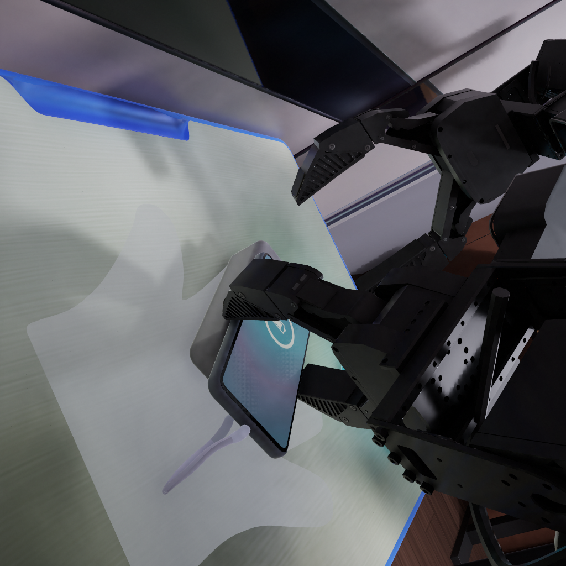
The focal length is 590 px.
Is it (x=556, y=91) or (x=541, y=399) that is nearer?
(x=541, y=399)

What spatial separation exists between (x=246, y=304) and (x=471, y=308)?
148 mm

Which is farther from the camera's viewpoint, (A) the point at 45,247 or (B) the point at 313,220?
(B) the point at 313,220

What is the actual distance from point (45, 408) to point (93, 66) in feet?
0.858

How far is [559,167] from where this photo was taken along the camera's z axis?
11.50 inches

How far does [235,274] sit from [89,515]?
220 millimetres

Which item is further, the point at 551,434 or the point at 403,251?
the point at 403,251

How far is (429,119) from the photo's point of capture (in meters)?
0.457

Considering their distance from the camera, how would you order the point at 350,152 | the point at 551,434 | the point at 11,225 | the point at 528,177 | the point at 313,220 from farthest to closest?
1. the point at 313,220
2. the point at 350,152
3. the point at 11,225
4. the point at 528,177
5. the point at 551,434

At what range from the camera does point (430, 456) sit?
0.734ft

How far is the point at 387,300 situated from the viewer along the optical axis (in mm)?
309

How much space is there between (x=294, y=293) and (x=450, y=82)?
24.97 inches

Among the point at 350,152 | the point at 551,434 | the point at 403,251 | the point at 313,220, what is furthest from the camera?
the point at 313,220

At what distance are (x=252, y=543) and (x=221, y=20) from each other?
0.375 meters

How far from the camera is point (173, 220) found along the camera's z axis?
18.75 inches

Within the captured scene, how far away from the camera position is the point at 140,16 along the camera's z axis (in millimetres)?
404

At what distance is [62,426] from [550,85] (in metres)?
0.437

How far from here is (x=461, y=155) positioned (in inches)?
17.81

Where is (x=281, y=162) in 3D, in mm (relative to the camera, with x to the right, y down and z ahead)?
(-2, -147, 729)

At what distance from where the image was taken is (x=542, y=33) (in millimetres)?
805

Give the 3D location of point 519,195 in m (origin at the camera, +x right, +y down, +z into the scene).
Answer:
(0.118, -0.044, 0.296)

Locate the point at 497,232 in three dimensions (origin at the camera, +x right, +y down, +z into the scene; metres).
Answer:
(0.106, -0.025, 0.294)

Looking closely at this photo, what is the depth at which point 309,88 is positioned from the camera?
65.0cm
